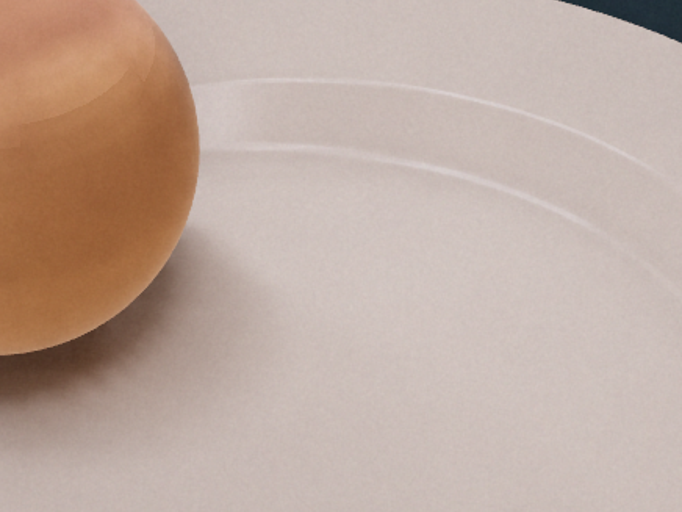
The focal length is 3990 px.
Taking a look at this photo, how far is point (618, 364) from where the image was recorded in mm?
611

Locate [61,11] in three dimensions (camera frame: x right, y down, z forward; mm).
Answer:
(-40, -35, 580)

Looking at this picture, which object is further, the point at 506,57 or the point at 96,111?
the point at 506,57

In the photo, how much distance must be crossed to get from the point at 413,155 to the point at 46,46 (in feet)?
0.30

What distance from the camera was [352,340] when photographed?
2.014 feet

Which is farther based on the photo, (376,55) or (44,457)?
(376,55)

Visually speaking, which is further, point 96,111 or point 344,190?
point 344,190

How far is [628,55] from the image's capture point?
650 mm

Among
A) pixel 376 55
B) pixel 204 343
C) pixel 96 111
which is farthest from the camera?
pixel 376 55

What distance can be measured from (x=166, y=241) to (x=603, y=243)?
7.8cm

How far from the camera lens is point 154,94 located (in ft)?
1.92

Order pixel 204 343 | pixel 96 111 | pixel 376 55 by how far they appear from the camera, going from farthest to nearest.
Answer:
pixel 376 55, pixel 204 343, pixel 96 111

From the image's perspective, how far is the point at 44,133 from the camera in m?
0.57

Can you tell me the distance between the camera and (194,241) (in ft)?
2.07

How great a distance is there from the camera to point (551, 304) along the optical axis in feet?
2.04

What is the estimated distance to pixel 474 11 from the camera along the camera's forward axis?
658 millimetres

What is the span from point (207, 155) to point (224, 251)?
2.3 cm

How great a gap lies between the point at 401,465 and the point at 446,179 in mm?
68

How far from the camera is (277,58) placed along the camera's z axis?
653mm

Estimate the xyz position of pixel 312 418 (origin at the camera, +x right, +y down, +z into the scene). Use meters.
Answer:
(-0.004, 0.024, 0.600)

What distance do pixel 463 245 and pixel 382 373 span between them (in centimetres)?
3.4

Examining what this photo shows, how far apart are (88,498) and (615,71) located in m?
0.12

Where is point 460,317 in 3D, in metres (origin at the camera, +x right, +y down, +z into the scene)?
(0.019, 0.009, 0.619)
